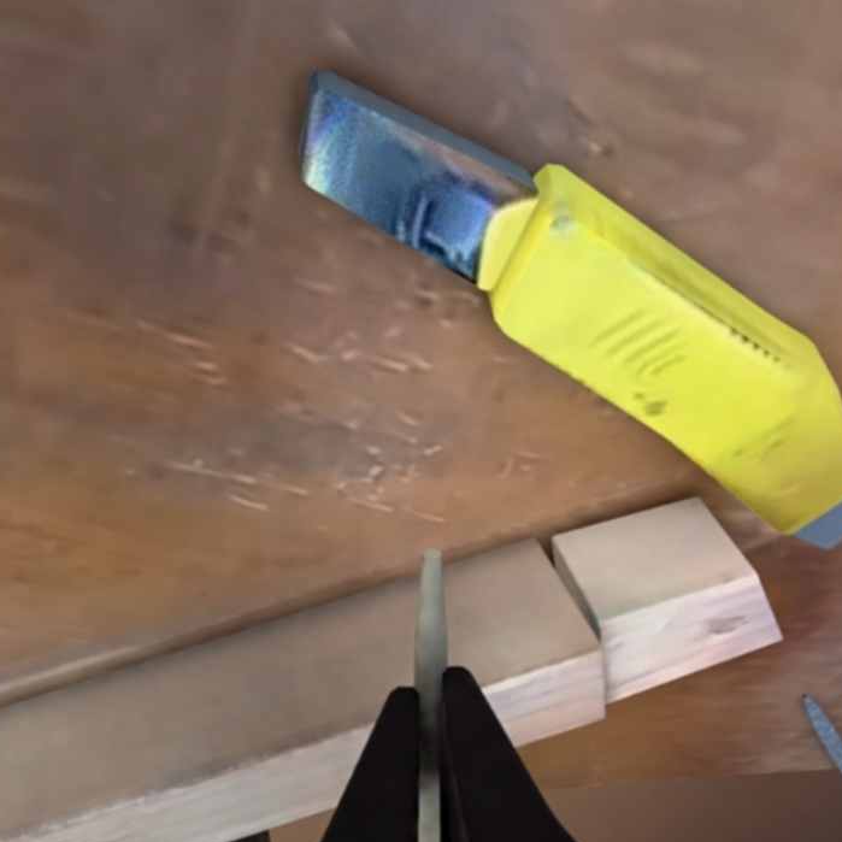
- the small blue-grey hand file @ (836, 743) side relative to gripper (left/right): right
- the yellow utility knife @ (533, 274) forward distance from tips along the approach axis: 6.6 centimeters
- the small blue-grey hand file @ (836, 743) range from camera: 34.6 centimeters
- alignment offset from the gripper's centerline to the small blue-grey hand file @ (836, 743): 15.6 centimeters right; 19.0 centimeters down
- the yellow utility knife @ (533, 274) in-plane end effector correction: 1.9 centimeters right; 3.4 centimeters up
